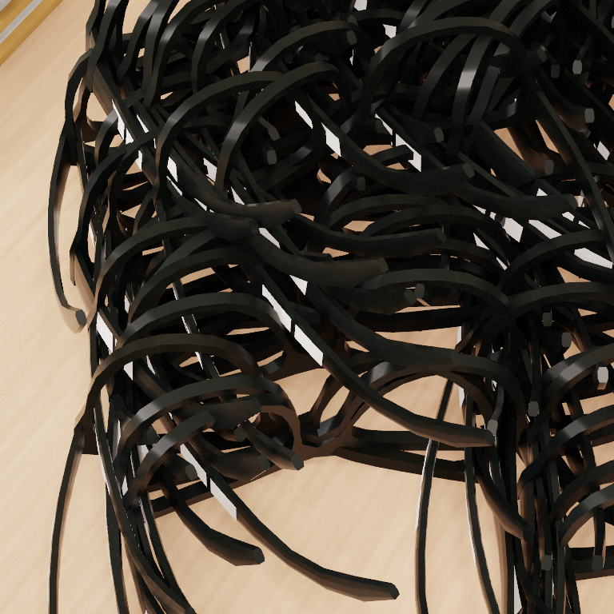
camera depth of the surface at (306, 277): 59 cm
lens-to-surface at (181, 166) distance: 63 cm
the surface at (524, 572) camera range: 58 cm
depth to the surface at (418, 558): 59 cm
